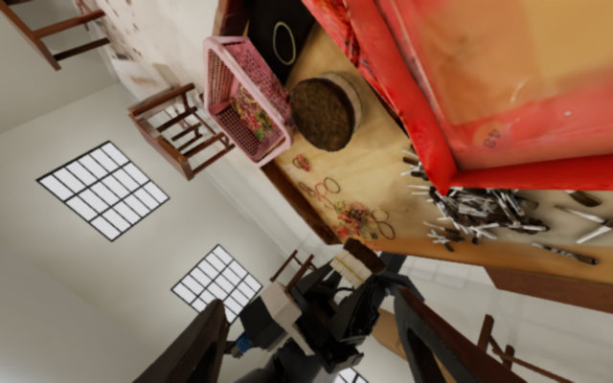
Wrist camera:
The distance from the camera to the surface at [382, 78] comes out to 14.0 centimeters.
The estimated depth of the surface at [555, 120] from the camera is 12.1 centimeters.
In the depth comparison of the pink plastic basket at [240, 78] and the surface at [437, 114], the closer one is the surface at [437, 114].
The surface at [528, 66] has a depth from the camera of 11.6 centimeters.
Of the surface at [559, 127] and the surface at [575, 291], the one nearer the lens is the surface at [559, 127].
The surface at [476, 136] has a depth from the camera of 15.1 centimeters.
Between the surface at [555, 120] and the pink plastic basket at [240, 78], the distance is 27.5 centimeters.
